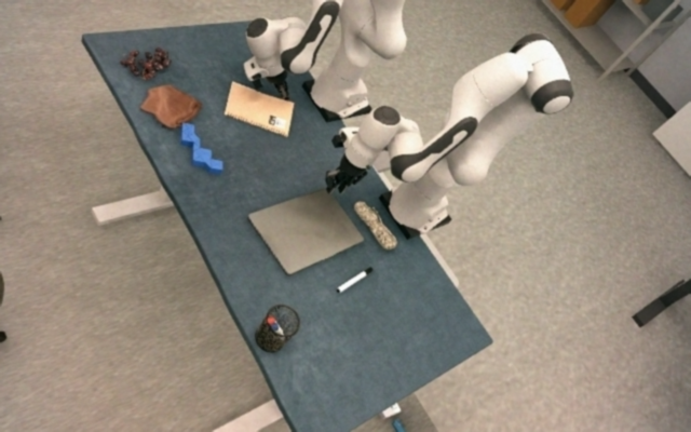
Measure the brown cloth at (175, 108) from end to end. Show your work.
Real span ≈ 15.6 cm
Edges: (147, 90), (191, 119)
Span in the image = √((191 − 147)² + (119 − 90)²) = 53 px
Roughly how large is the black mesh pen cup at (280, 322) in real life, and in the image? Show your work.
Real span ≈ 13.0 cm
Edges: (258, 346), (294, 309)
Span in the image = √((294 − 258)² + (346 − 309)²) = 52 px
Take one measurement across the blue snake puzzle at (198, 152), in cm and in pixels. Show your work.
Real span ≈ 17.1 cm
Edges: (180, 129), (215, 173)
Span in the image = √((215 − 180)² + (173 − 129)²) = 56 px
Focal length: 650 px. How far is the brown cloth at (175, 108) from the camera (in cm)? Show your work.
Depth = focal length × real span ÷ span in the image = 650 × 15.6 ÷ 53 = 191.3 cm
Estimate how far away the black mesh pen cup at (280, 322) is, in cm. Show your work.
Depth = focal length × real span ÷ span in the image = 650 × 13.0 ÷ 52 = 162.5 cm
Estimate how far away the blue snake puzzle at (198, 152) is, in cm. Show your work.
Depth = focal length × real span ÷ span in the image = 650 × 17.1 ÷ 56 = 198.5 cm
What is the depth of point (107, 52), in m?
1.977
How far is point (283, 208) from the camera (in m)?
1.899
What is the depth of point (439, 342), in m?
1.883
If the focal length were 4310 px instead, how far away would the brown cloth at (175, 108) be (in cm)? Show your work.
Depth = focal length × real span ÷ span in the image = 4310 × 15.6 ÷ 53 = 1268.6 cm
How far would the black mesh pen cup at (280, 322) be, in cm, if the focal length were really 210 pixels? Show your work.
Depth = focal length × real span ÷ span in the image = 210 × 13.0 ÷ 52 = 52.5 cm
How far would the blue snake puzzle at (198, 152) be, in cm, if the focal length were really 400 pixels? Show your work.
Depth = focal length × real span ÷ span in the image = 400 × 17.1 ÷ 56 = 122.1 cm
